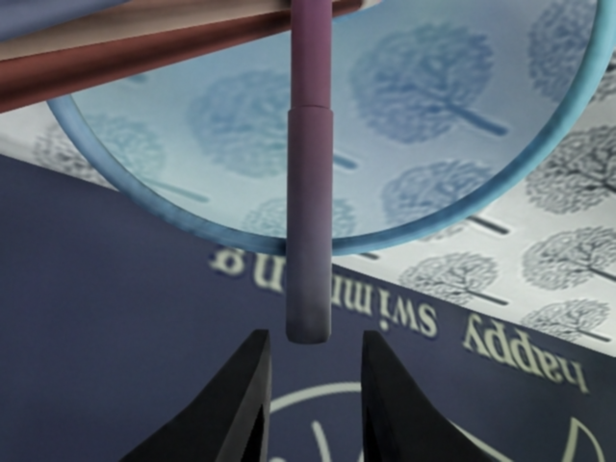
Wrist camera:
<question>Estimate how far from the lens the pink-purple stick near [315, 321] is.
a) 6.3 centimetres b) 11.0 centimetres c) 3.7 centimetres d) 2.1 centimetres</question>
<answer>b</answer>
<question>Along the viewing direction, how far away is the spot at pixel [99, 28]?
a) 8.0 centimetres b) 17.4 centimetres c) 37.9 centimetres</question>
<answer>a</answer>
<question>How far is the spot at pixel [505, 309] from me, looking through this camera?
a) 67.9 centimetres b) 14.8 centimetres c) 31.7 centimetres</question>
<answer>c</answer>
